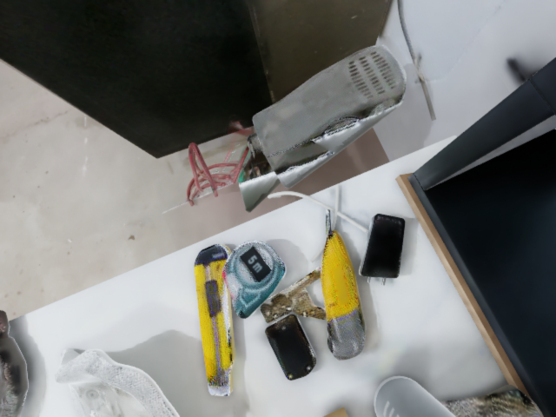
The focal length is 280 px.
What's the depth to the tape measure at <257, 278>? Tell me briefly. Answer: 10.7 inches, roughly.
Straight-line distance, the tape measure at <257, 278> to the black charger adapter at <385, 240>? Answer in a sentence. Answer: The distance is about 5.1 inches.
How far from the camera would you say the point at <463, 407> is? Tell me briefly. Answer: Close to 9.9 inches.
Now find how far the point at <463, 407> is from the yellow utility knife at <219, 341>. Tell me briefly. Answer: Somewhere around 9.2 inches.
